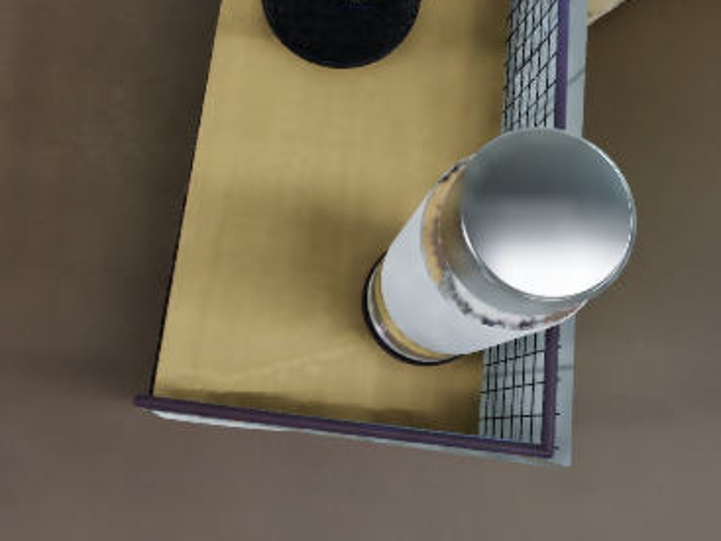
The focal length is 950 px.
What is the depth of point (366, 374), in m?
0.452
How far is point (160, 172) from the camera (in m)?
0.630
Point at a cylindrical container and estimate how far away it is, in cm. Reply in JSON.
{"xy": [423, 303], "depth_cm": 32.0}
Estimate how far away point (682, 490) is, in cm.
59.9
